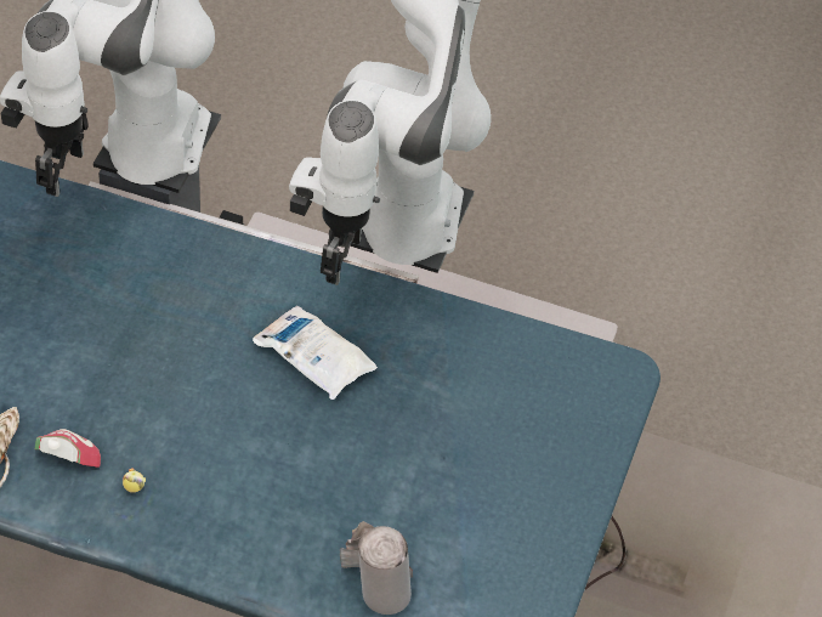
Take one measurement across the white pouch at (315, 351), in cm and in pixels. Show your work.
Real span ~ 9.4 cm
Edge pixels: (301, 372), (332, 329)
Apparent span = sqrt((332 - 301)**2 + (372 - 329)**2) = 53 px
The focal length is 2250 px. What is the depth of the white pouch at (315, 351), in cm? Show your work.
Depth = focal length * real span / apparent span = 2250 * 9.4 / 53 = 399.1 cm
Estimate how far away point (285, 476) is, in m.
3.73
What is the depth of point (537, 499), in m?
3.72
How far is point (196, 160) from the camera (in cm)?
413.3
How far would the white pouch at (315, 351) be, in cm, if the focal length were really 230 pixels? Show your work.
Depth = focal length * real span / apparent span = 230 * 9.4 / 53 = 40.8 cm
